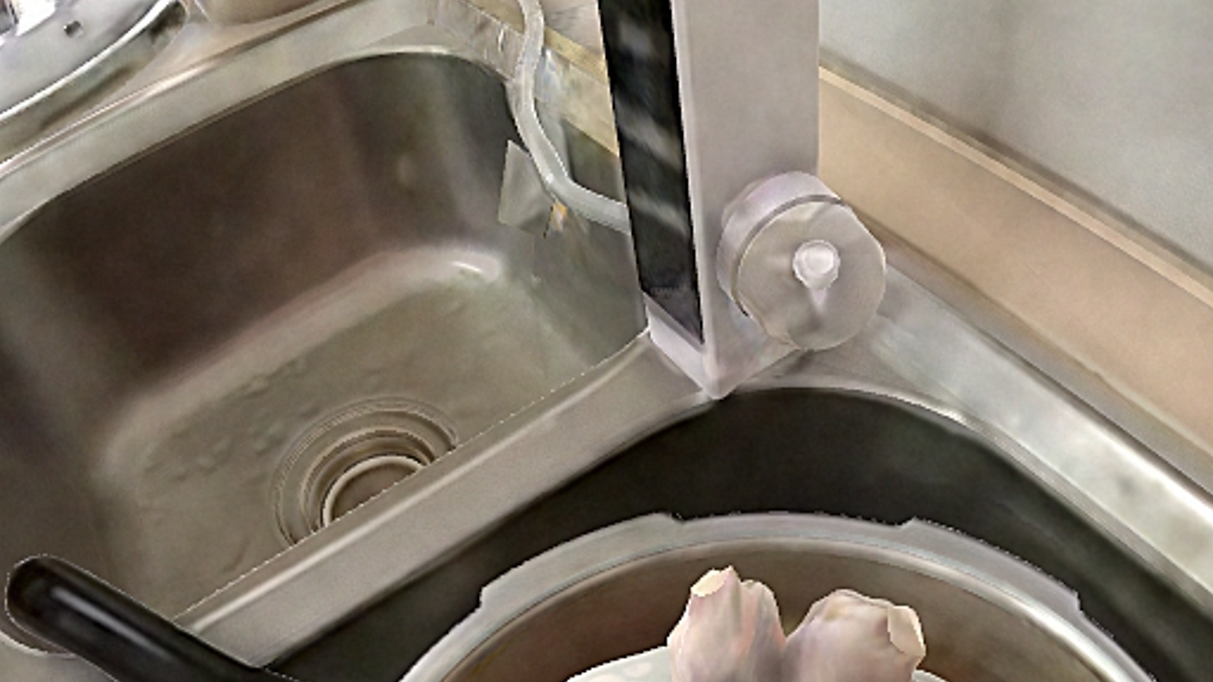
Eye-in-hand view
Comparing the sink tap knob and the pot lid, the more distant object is the pot lid.
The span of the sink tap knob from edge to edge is 0.052 m.
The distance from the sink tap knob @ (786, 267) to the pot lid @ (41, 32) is 0.532 m.
